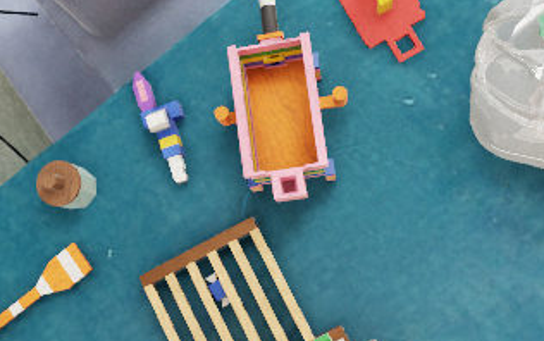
Operator: From where this photo was taken, how far away is the multicoloured wooden toy near (276, 128)?
Robot: Around 68.8 centimeters
Operator: Depth check: is pixel (12, 154) in front of the orange white striped toy near (59, 269) from the camera's point of view? True or false?
Robot: False
Operator: I want to know how far the jar near (90, 183) is from the camera.
Robot: Around 72.7 centimeters
Operator: From the camera's point of view, which is nearer: the brown wooden lid near (55, 183) or pixel (49, 99)?
Robot: The brown wooden lid near (55, 183)
Operator: what's the real distance the brown wooden lid near (55, 183) to the orange white striped toy near (59, 269)
Robot: Around 11.2 centimeters
Operator: Estimate depth: pixel (324, 328).
Robot: Around 69.4 centimeters
Operator: Which is further off, pixel (105, 52) or pixel (49, 305)?
Robot: Pixel (105, 52)
